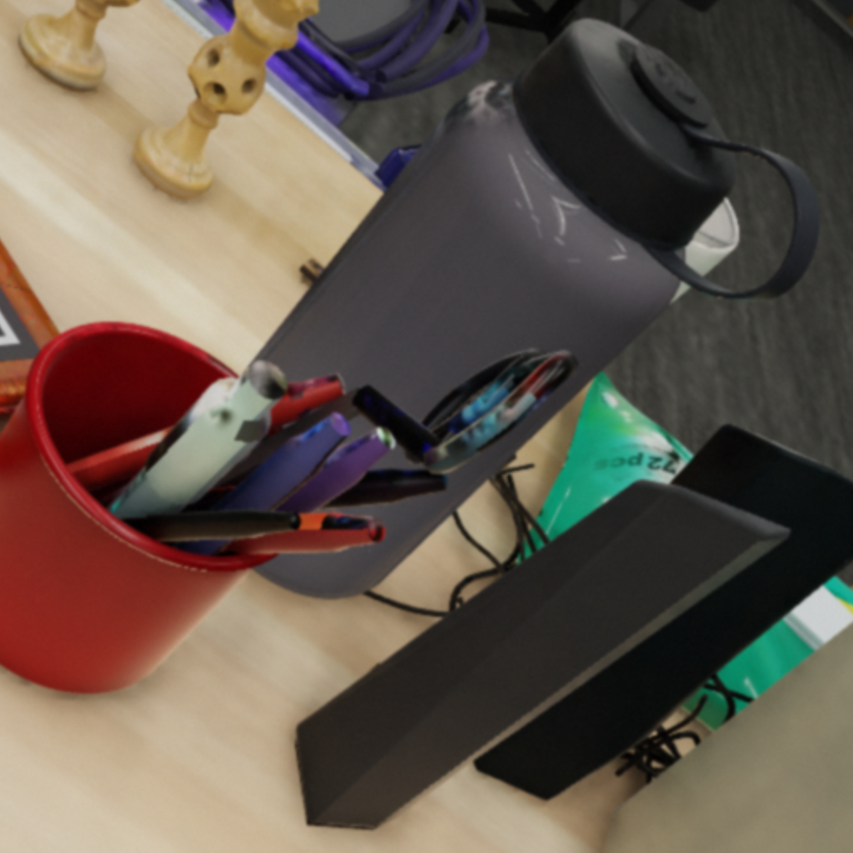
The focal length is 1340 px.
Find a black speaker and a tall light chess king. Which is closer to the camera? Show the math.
Black speaker: at (342, 776), depth: about 42.8 cm
Tall light chess king: at (255, 34), depth: about 52.2 cm
Comparison: 42.8 < 52.2
Answer: black speaker
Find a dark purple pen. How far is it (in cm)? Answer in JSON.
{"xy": [307, 458], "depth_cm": 33.5}
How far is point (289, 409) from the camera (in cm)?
39.7
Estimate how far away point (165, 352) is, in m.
0.402
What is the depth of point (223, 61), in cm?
53.5
